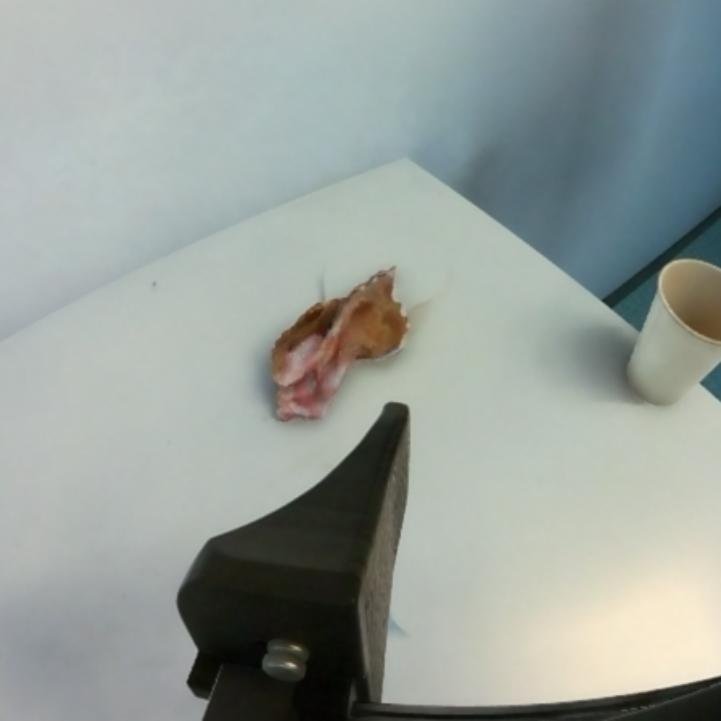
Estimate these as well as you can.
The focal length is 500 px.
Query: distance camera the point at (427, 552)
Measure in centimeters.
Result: Around 26.7 cm
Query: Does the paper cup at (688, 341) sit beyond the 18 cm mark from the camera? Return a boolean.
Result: True
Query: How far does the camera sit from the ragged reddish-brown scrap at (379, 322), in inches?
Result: Around 13.5 in
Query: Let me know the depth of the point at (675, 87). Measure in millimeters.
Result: Around 733 mm
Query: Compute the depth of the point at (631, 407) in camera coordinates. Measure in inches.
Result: Around 12.3 in
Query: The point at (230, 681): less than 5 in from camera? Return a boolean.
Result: True
